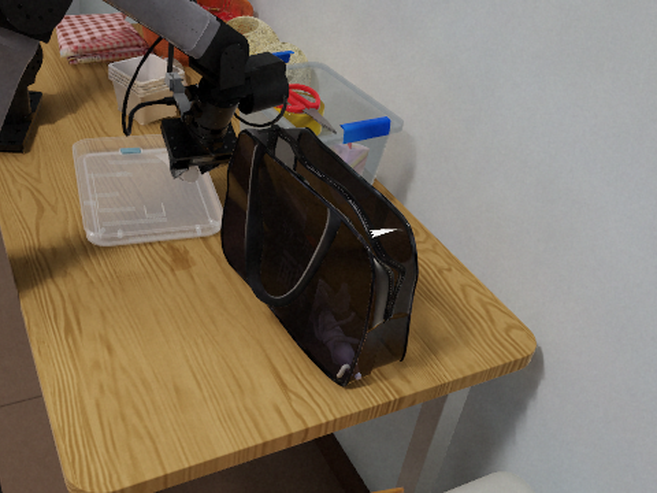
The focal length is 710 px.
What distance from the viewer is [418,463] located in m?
1.072

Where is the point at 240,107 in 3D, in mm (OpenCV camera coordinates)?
(-119, -187, 948)

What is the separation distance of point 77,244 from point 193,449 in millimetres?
376

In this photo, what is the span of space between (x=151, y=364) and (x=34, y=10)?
391mm

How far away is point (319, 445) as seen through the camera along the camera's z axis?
1633 millimetres

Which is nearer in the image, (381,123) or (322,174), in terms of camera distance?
(322,174)

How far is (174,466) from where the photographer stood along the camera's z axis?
689mm

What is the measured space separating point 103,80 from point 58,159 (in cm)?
31.6

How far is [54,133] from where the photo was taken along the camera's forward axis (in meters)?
1.174

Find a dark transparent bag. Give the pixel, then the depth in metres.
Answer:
[322, 237], 0.760 metres

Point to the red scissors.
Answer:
(301,103)

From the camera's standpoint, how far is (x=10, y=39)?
67.7 cm

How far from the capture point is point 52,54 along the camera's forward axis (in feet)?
4.695

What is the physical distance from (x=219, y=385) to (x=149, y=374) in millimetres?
79

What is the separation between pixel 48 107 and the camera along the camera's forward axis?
1.245 meters

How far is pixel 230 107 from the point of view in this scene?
89.9 cm

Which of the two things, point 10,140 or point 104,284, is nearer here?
point 104,284

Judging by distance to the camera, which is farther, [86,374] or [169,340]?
[169,340]

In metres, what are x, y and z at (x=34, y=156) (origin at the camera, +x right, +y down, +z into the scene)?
(-0.469, -0.143, 1.107)
